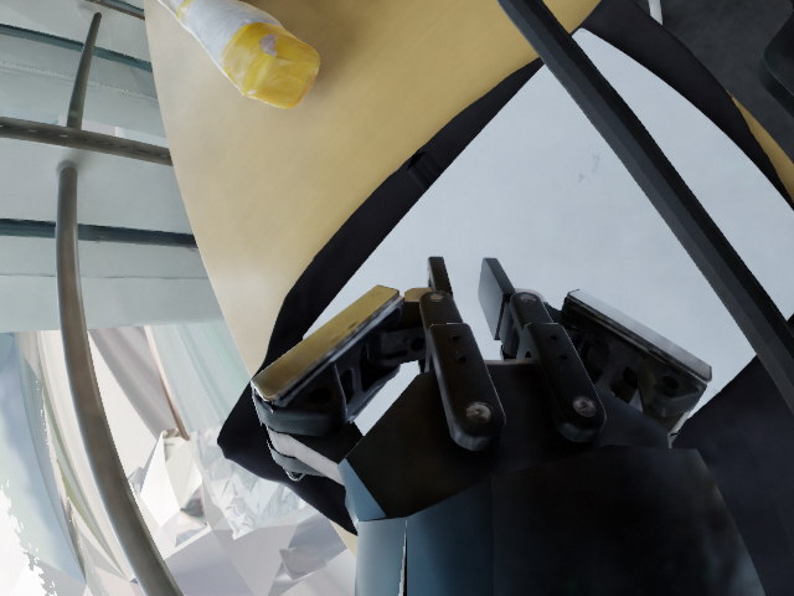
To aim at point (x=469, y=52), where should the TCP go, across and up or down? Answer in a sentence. Relative to where the gripper currently aims, point (x=469, y=52) lies 24 mm right and 119 mm up.
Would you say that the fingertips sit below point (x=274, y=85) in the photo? Yes.
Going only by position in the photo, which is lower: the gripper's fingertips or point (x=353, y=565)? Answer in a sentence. In the photo, point (x=353, y=565) appears lower than the gripper's fingertips.
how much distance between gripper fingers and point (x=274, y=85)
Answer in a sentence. Distance from the claw tips to point (x=274, y=85) is estimated at 227 mm.
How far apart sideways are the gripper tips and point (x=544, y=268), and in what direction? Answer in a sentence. To be in line with point (x=544, y=268), the fingertips should slide 49 mm right.
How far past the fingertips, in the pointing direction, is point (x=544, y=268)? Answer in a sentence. The along-axis distance from the fingertips to point (x=544, y=268) works out to 18 mm.
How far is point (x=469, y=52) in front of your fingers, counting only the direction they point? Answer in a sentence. The forward offset of point (x=469, y=52) from the gripper's fingertips along the gripper's axis is 136 mm.
